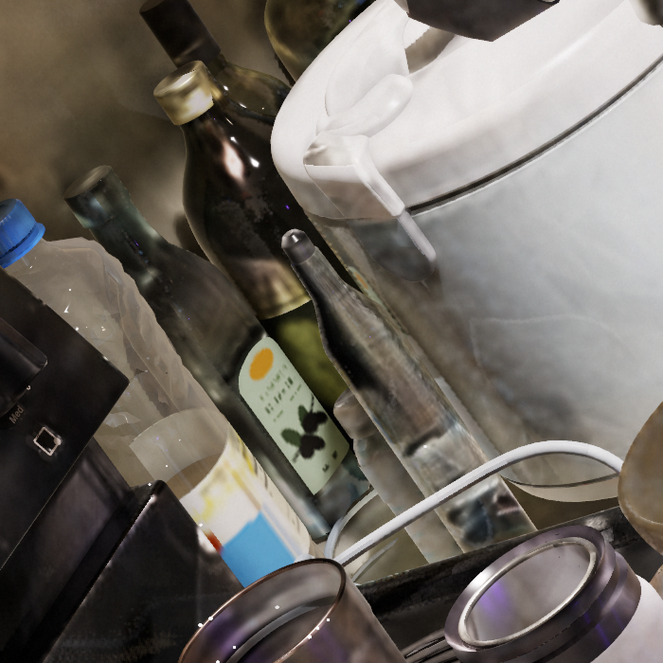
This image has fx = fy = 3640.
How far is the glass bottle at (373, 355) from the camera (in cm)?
184.4
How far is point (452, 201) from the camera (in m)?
1.76
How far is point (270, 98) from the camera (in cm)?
207.9
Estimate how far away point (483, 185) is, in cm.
175.2
